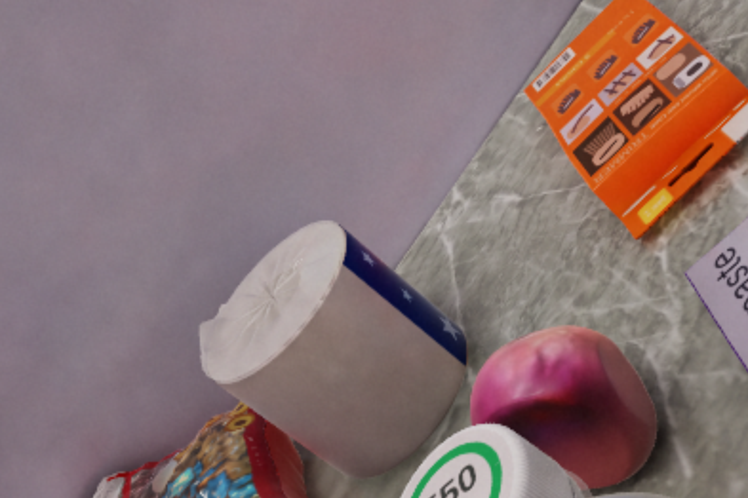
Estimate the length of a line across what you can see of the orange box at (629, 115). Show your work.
Physical size ~ 10.1 cm
Edge pixels: (576, 168), (702, 46)
Apparent size = sqrt((702 - 576)**2 + (168 - 46)**2) = 175 px
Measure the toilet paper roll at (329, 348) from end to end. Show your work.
Physical size ~ 14.0 cm
Edge pixels: (245, 276), (431, 434)
Apparent size = sqrt((431 - 245)**2 + (434 - 276)**2) = 244 px
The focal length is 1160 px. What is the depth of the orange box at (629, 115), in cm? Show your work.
Distance from the camera = focal length * physical size / apparent size = 1160 * 10.1 / 175 = 66.9 cm
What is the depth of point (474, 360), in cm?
65.2
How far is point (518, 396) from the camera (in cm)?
47.3
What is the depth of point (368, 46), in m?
0.798
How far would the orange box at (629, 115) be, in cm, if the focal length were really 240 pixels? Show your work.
Distance from the camera = focal length * physical size / apparent size = 240 * 10.1 / 175 = 13.9 cm
